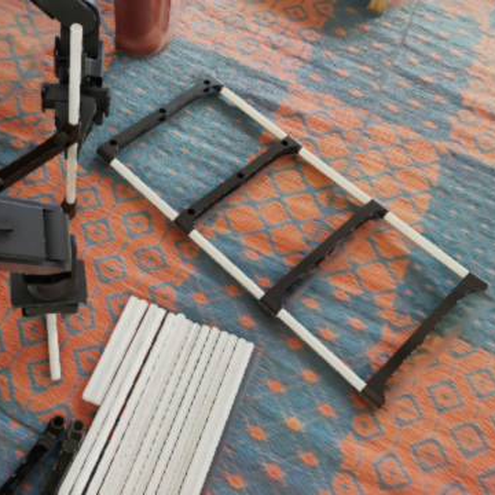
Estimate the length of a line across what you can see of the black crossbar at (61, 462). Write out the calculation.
Actual span ≈ 9.9 cm
Edges: (50, 490), (81, 419)
Span in the image = √((81 - 50)² + (490 - 419)²) = 77 px
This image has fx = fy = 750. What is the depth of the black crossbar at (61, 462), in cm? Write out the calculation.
Depth = focal length × actual span / span in the image = 750 × 9.9 / 77 = 96.4 cm
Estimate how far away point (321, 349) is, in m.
1.117
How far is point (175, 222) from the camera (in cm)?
121.5
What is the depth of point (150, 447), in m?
1.013
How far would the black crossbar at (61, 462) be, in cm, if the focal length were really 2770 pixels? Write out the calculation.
Depth = focal length × actual span / span in the image = 2770 × 9.9 / 77 = 356.1 cm
